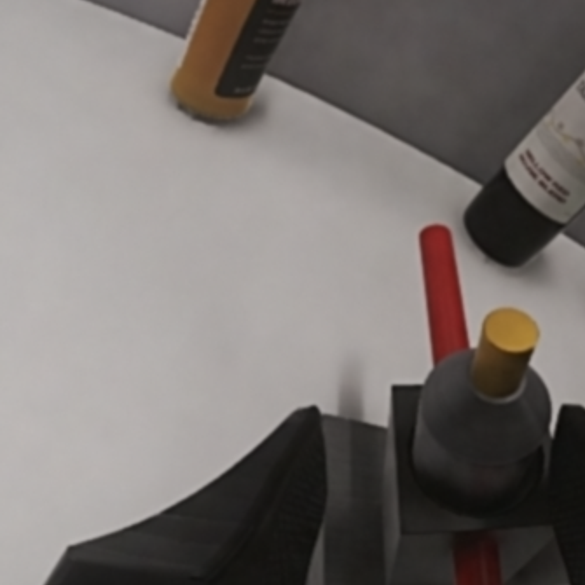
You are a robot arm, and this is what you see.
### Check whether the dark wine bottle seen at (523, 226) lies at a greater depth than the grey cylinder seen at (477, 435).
yes

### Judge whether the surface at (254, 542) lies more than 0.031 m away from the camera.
yes

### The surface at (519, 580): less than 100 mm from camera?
no

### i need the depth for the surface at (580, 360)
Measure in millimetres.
347 mm

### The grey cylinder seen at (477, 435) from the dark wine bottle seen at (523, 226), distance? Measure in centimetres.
27.4 cm

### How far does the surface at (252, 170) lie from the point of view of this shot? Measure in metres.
0.324 m

